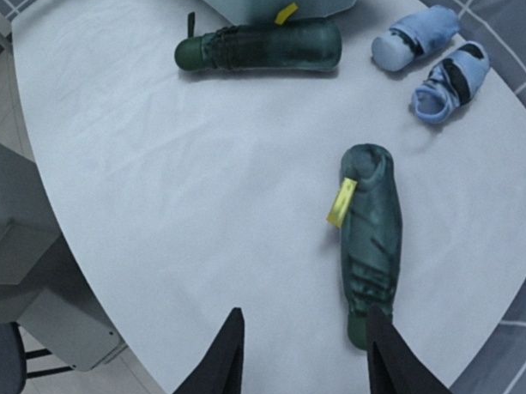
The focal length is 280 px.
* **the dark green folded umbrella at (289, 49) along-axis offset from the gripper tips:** 9.3 in.
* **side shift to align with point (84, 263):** Left 8.6 in.
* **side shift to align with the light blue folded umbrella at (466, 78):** Right 7.5 in.
